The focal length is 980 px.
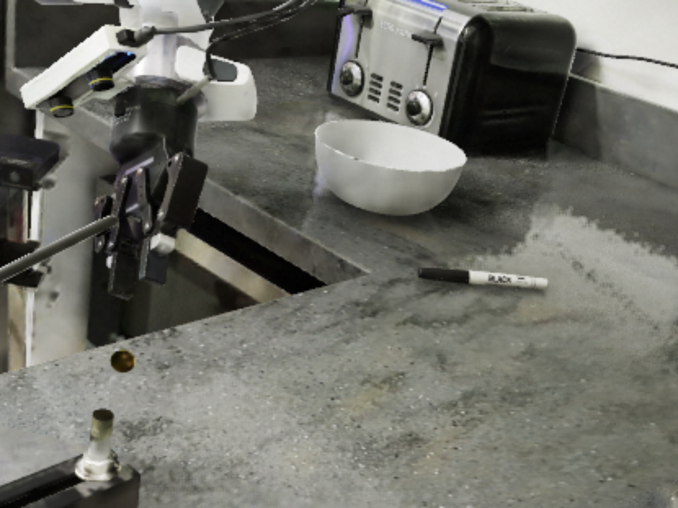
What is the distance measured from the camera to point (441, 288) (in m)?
0.916

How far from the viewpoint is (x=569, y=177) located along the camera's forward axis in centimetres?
132.0

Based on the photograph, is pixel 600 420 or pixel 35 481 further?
pixel 600 420

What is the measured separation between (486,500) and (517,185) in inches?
26.84

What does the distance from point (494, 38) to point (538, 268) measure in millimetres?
401

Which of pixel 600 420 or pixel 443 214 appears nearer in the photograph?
pixel 600 420

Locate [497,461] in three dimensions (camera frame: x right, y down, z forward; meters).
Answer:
(0.109, 0.142, 0.668)

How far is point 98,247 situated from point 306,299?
186mm

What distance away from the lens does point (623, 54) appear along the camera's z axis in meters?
1.411

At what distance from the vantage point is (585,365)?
2.694 feet

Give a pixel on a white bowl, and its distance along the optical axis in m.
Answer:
[371, 155], 1.165 m

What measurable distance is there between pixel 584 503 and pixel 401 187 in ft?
1.497

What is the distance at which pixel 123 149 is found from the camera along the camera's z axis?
85.1 centimetres

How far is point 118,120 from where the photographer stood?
84.8cm

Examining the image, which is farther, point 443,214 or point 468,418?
point 443,214

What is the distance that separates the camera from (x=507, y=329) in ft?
2.820

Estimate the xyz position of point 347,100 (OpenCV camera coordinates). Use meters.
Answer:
(0.012, -0.227, 1.448)

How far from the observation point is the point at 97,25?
1.414 metres
